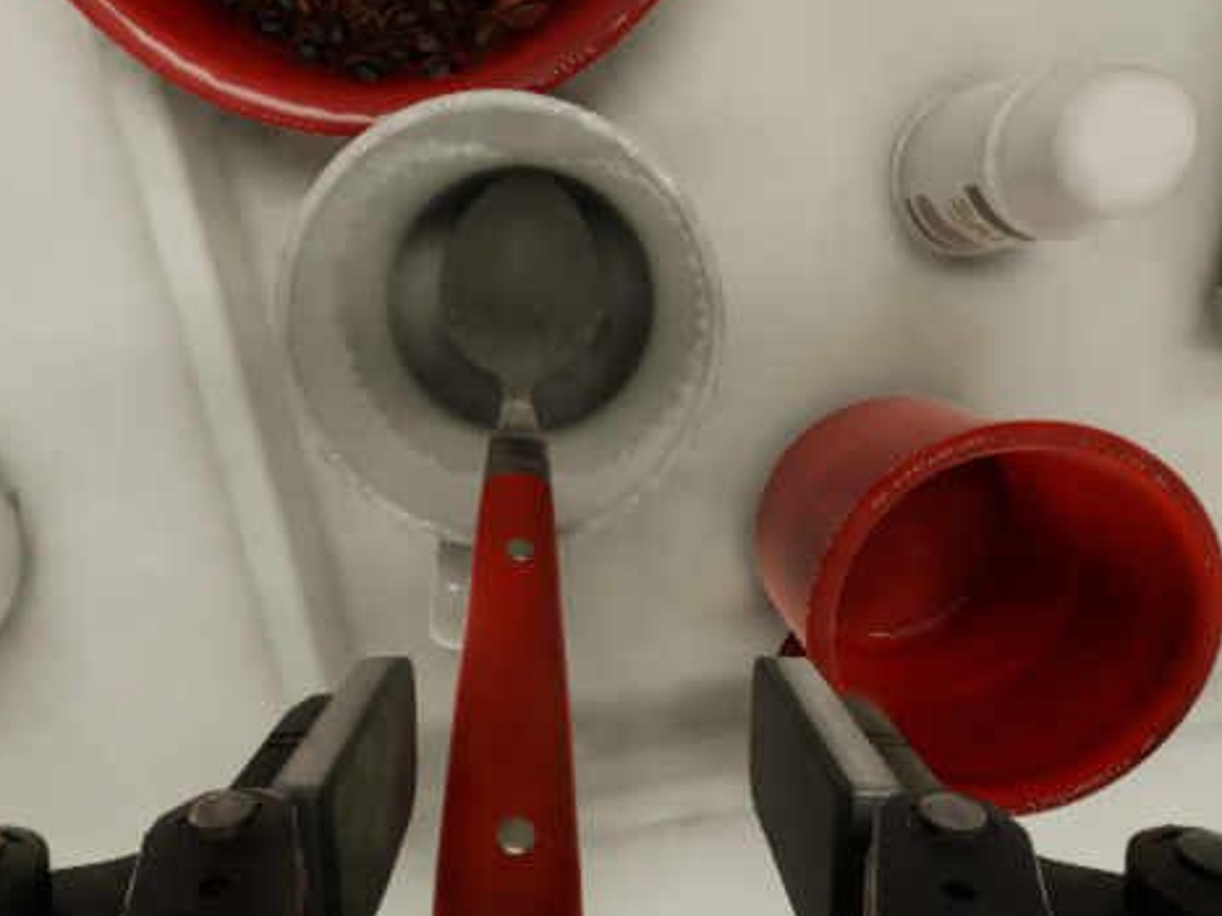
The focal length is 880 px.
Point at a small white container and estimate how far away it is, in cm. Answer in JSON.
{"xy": [1139, 137], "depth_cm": 17.4}
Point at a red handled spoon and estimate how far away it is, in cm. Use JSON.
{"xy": [490, 289], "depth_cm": 22.5}
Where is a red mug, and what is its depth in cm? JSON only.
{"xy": [1029, 647], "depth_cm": 24.1}
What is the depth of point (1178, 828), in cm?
7.3
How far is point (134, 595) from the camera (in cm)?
27.4
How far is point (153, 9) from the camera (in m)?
0.185
